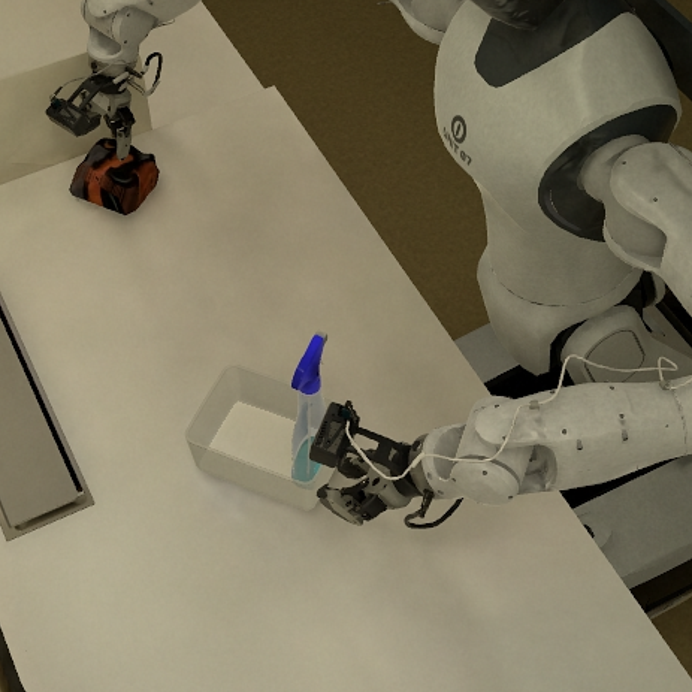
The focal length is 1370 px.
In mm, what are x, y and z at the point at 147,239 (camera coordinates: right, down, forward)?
(-338, -181, 2314)

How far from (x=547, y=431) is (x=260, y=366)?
0.799m

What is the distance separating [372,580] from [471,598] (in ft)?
0.454

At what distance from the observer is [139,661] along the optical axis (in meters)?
1.853

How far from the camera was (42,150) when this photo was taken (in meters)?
2.406

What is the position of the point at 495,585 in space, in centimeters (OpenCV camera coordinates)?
(20.7, 33.2, 191.1)

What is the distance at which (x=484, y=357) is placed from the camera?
104.04 inches

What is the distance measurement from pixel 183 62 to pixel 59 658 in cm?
128.0

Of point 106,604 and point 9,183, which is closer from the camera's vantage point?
point 106,604

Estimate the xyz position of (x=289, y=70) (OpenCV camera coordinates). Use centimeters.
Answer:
(-15.3, -74.1, 367.1)

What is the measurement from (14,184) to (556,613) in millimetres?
1208

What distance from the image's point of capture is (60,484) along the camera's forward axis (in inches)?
79.60

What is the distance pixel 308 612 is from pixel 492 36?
2.657ft

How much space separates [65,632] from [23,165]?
2.991 ft

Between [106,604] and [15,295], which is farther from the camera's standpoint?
[15,295]

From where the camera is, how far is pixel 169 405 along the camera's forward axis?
6.910 ft

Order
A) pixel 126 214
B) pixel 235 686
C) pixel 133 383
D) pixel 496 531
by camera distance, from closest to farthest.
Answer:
pixel 235 686 < pixel 496 531 < pixel 133 383 < pixel 126 214

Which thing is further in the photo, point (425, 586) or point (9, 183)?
point (9, 183)

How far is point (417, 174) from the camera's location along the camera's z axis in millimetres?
3427

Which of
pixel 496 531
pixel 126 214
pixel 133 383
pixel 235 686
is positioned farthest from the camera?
pixel 126 214

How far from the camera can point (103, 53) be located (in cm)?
216.3

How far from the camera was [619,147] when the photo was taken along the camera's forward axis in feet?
5.458

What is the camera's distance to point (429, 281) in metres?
3.215
